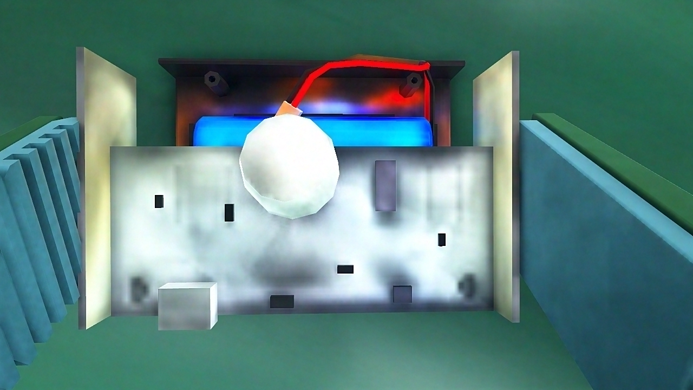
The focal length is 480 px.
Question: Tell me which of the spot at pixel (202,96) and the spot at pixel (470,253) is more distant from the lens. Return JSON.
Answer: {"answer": "spot at pixel (202,96)"}

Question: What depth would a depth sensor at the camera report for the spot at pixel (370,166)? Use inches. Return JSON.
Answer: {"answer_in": 3.3}

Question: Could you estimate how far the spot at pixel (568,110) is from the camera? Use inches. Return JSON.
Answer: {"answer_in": 6.2}

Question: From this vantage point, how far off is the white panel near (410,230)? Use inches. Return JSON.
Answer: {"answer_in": 3.3}

